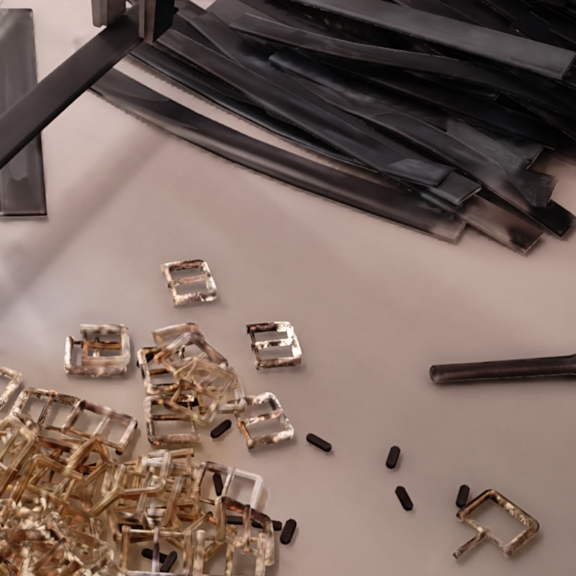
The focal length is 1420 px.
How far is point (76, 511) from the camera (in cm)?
48.3
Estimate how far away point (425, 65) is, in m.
0.677
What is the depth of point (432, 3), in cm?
70.9
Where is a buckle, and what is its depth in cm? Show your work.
Location: (295, 361)
Opposite edges: (251, 347), (297, 342)
Size in the image = sqrt((297 - 251)^2 + (347 - 342)^2) = 46 px
Physical size ≈ 1.8 cm
Depth = focal length * physical size / size in the image = 1420 * 1.8 / 46 = 55.6 cm
